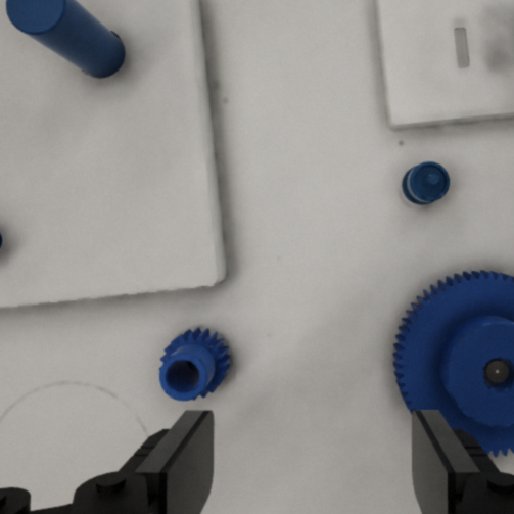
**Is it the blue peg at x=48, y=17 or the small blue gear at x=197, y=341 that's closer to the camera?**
blue peg

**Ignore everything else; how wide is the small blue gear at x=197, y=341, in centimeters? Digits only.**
2.7

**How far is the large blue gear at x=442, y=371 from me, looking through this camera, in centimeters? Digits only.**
15.9

